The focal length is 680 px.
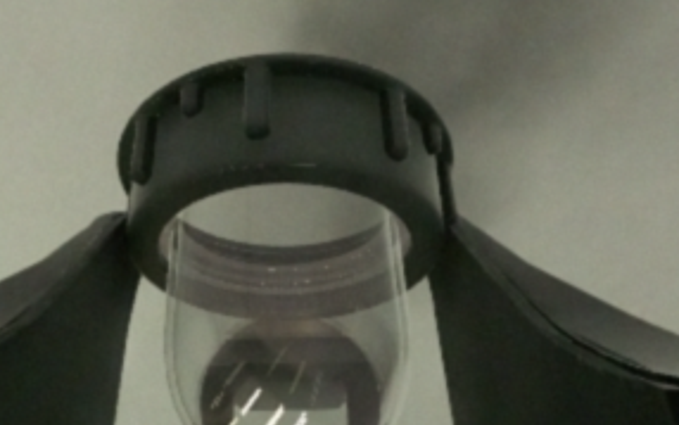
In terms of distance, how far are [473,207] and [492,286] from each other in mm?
116

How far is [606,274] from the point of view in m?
0.22

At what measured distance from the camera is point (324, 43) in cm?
20.1

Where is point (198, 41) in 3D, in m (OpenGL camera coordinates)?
(-0.045, 0.053, -0.208)

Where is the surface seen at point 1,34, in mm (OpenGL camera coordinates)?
(-116, 61, -219)

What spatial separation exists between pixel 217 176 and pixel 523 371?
0.05 metres

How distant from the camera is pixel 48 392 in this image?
0.305 ft

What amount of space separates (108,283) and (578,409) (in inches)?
3.31

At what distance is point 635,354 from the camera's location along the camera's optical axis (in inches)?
2.99

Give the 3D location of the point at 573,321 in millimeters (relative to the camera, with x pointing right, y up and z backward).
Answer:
(29, -14, -90)

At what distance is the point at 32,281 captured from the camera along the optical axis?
3.85 inches

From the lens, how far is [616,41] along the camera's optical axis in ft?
0.61

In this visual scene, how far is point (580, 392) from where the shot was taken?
0.256ft

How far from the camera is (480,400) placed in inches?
4.54

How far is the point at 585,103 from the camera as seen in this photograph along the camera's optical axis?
19.7 centimetres
